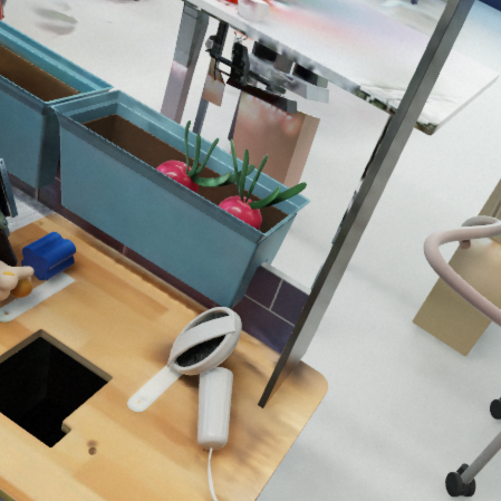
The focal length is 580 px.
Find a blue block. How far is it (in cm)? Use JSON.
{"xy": [57, 252], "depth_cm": 61.2}
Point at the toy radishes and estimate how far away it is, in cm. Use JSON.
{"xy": [171, 169], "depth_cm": 59.0}
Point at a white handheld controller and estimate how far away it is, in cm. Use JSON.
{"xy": [214, 340], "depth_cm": 56.3}
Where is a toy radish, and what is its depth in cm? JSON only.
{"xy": [240, 206], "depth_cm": 57.6}
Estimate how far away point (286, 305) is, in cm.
62.6
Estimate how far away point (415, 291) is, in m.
1.92
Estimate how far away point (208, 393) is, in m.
0.55
